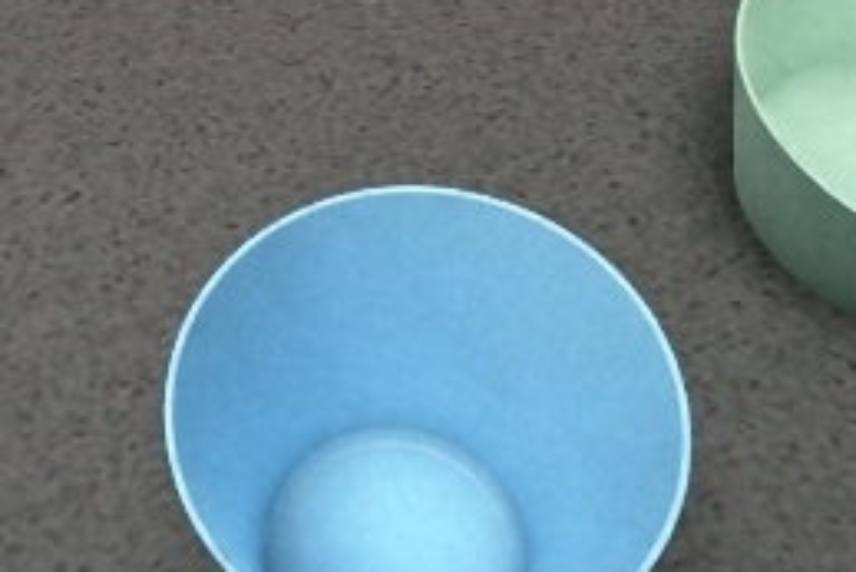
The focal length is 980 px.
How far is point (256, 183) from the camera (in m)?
0.263
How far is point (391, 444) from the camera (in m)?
0.218
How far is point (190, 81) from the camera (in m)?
0.284
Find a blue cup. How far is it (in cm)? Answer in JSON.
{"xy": [381, 355], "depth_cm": 19.7}
